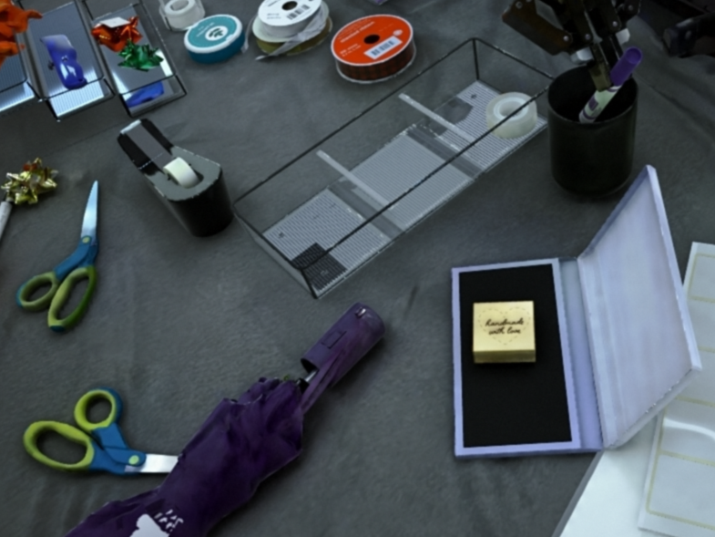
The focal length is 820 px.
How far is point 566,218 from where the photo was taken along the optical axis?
79.2 centimetres

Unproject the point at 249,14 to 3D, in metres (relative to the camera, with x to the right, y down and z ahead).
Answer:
(-0.146, -0.343, 1.139)

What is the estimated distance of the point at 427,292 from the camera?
2.527 feet

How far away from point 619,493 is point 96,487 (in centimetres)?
43.6

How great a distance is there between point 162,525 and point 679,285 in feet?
1.374

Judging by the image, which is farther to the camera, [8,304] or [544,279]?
[8,304]

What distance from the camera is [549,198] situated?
813mm

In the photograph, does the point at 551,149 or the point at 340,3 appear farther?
the point at 340,3

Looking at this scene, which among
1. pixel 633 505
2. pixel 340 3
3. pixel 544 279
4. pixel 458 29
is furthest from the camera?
pixel 340 3

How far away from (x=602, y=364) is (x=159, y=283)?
0.447m

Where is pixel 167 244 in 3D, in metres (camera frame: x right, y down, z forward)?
(-0.201, -0.025, 0.887)

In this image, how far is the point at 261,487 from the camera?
0.679 m

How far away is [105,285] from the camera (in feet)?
2.847

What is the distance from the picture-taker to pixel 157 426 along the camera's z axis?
74.1 centimetres

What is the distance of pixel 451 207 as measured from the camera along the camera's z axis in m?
0.833

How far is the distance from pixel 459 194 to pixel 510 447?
0.964 ft

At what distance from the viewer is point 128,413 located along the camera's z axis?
75.7cm
